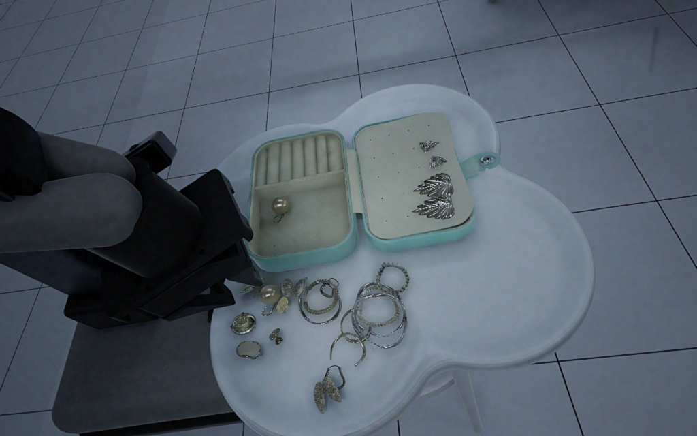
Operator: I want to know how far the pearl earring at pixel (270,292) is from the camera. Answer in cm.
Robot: approx. 35.9cm
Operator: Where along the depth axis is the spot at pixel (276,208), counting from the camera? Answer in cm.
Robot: approx. 40.8cm
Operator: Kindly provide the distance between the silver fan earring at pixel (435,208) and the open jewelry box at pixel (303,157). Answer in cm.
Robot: approx. 16.4cm
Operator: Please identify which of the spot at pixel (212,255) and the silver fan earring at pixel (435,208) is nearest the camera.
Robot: the spot at pixel (212,255)
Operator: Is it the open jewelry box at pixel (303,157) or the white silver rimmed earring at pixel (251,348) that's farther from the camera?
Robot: the open jewelry box
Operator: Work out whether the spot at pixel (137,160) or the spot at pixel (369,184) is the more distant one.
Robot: the spot at pixel (369,184)
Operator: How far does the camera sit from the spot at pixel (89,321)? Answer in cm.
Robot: approx. 67.6cm
